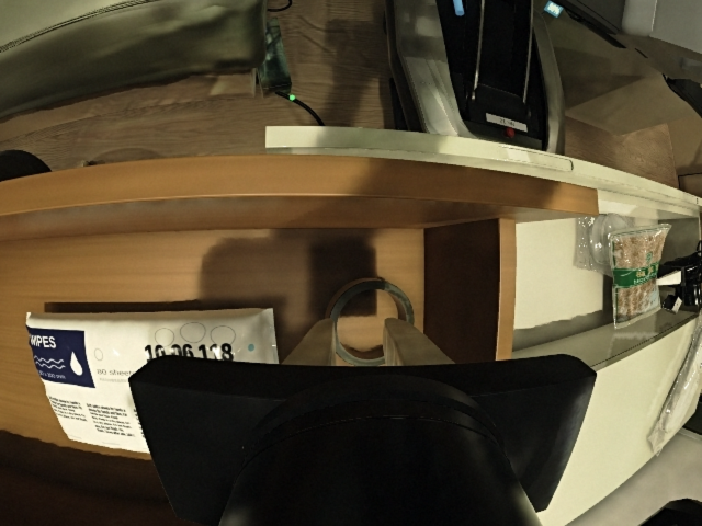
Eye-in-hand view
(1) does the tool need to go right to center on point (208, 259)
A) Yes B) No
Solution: B
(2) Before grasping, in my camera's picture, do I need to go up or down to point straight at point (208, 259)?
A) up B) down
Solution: A
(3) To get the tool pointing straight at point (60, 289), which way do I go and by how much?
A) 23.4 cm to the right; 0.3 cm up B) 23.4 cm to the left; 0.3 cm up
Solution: B
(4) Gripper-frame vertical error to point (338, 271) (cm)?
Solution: 0.8 cm up
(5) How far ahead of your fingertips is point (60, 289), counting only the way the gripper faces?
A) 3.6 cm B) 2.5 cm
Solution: A
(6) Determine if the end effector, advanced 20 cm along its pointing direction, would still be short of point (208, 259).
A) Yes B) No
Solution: B
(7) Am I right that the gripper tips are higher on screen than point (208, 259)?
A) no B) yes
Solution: A
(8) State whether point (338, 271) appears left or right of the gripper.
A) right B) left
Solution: B
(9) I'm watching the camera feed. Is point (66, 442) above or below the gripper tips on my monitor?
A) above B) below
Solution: B
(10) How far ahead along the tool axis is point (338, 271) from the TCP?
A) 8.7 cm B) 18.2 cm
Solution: A
